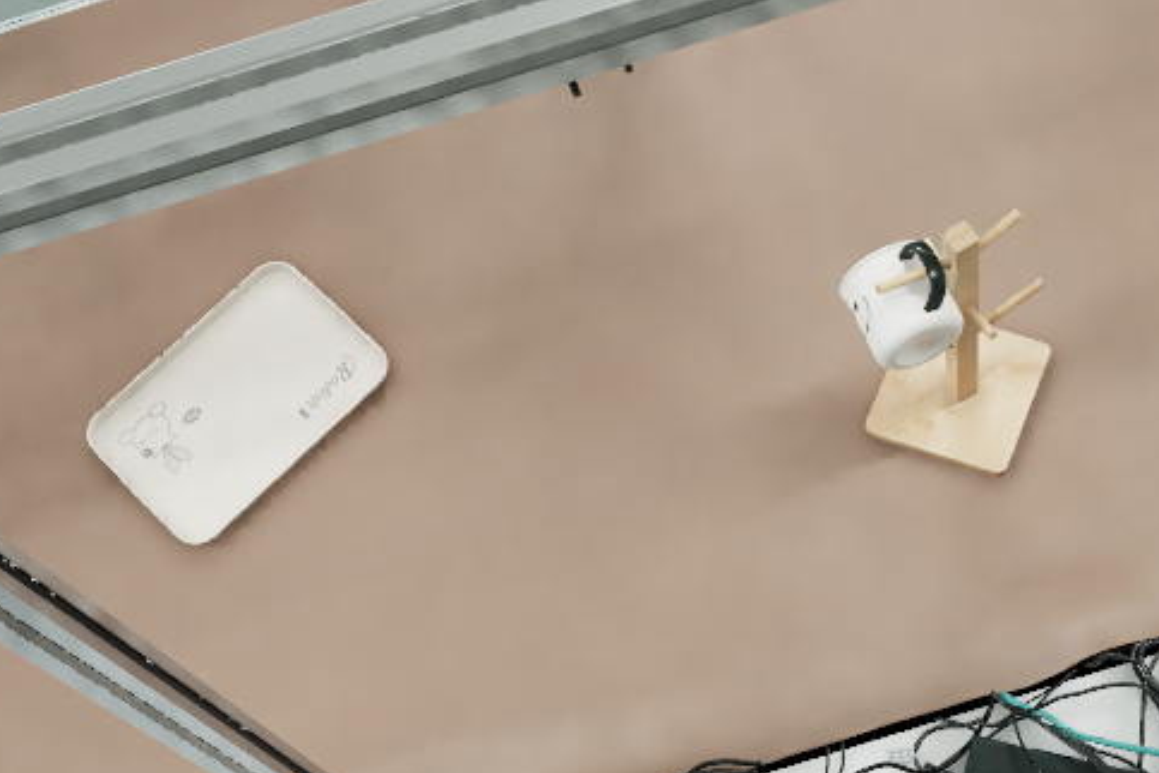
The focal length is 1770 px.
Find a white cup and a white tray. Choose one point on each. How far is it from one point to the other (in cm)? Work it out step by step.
White cup: at (934, 318), depth: about 161.9 cm
White tray: at (202, 435), depth: about 199.7 cm
Difference across the image: about 78.9 cm
Depth difference = 199.7 - 161.9 = 37.8 cm
Total distance = sqrt(difference across the image^2 + depth difference^2) = sqrt(78.9^2 + 37.8^2) = 87.5 cm
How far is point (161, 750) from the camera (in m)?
1.87
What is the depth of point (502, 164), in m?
2.08
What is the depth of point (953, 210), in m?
1.99
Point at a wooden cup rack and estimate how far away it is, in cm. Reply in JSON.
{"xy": [939, 411], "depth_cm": 188.7}
